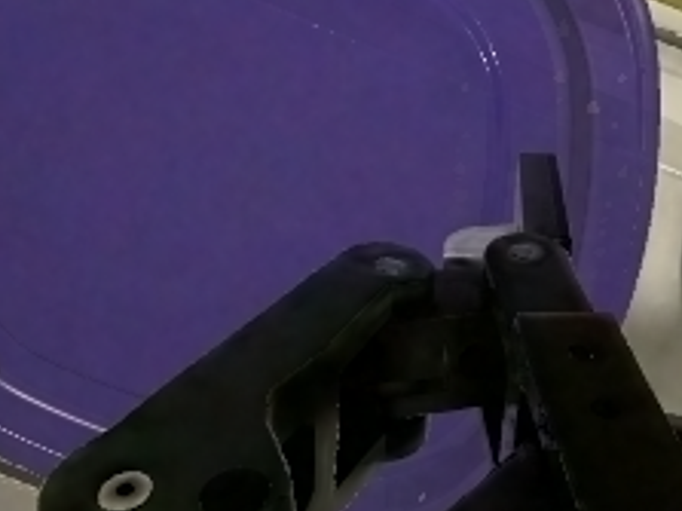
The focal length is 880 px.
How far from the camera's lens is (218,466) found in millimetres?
88

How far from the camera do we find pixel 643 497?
0.252 ft

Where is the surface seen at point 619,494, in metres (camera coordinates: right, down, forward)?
(0.024, 0.020, 0.077)

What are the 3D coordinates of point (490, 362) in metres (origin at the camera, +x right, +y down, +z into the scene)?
(0.021, 0.015, 0.124)

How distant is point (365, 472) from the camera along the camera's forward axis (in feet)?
0.401

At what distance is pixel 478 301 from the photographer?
12.2 centimetres

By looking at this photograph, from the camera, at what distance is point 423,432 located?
0.128 m

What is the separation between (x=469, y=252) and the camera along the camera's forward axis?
0.134 m

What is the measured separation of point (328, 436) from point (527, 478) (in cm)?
2.9

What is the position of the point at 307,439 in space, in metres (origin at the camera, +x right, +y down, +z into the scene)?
(-0.004, 0.021, 0.107)

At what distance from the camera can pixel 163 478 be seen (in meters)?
0.087

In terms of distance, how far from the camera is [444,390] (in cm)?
12.4

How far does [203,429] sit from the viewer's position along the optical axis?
0.092m
